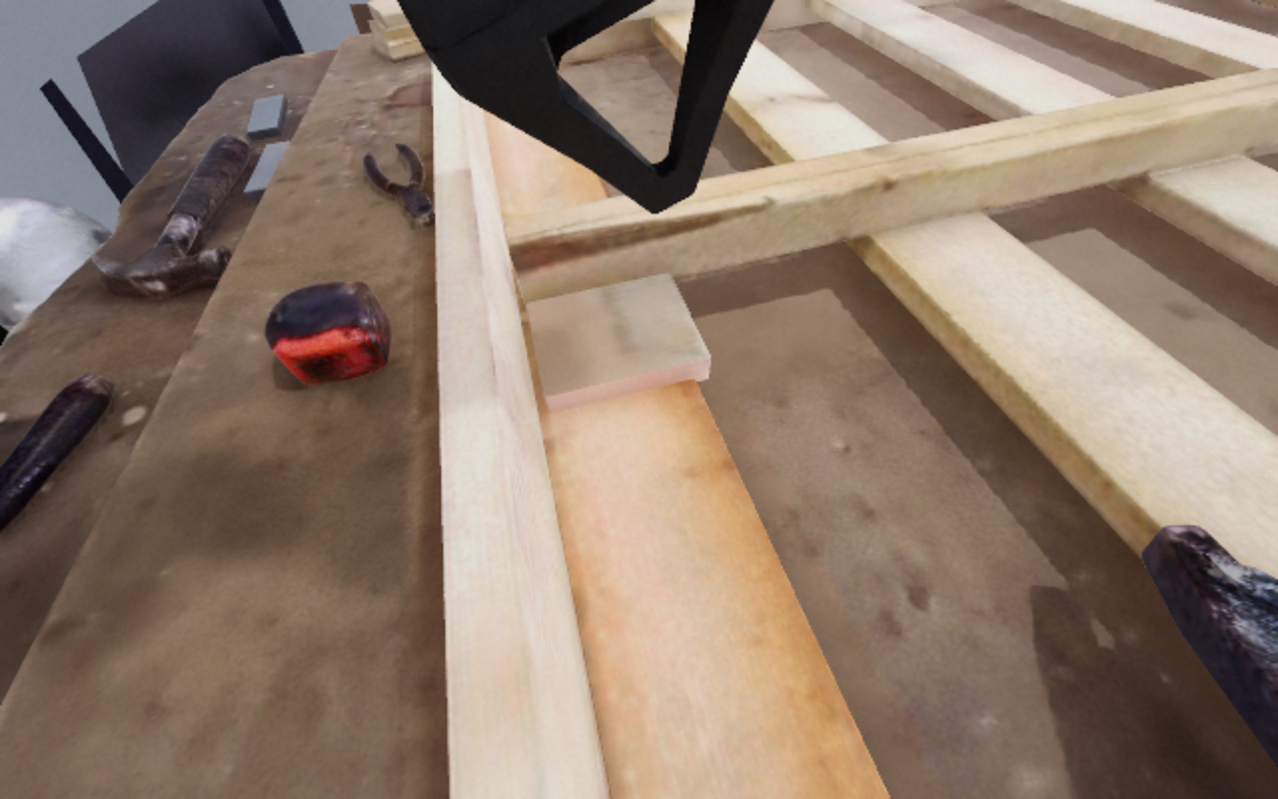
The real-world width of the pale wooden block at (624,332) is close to 8.3 centimetres.
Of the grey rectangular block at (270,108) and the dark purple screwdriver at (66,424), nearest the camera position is the dark purple screwdriver.
